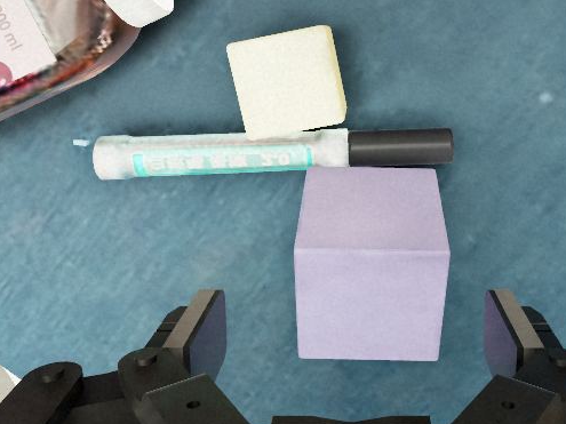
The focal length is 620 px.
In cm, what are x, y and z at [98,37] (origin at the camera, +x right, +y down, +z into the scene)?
(-6.2, -6.0, 21.5)

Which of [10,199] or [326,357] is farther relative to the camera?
[10,199]

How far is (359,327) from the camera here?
0.702 ft

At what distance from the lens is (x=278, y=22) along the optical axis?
0.240 metres

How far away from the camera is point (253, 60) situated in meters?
0.212

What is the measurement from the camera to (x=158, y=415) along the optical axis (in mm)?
121

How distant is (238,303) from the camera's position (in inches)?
10.93

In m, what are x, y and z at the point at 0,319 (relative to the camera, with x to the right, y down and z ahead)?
(-0.121, 0.045, 0.294)

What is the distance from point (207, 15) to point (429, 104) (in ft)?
0.313

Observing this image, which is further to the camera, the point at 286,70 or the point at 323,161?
the point at 323,161

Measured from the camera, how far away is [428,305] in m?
0.205

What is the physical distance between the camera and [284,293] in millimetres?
274

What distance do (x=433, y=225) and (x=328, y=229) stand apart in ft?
0.115

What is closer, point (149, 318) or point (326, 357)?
point (326, 357)

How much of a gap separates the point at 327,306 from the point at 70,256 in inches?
5.01

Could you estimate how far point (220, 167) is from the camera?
0.800ft

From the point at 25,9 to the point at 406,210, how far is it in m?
0.144

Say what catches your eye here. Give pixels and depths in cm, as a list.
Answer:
- dark bottle (15, 6): 21.1 cm
- purple cube (374, 217): 20.8 cm
- yellow cube (269, 98): 21.5 cm
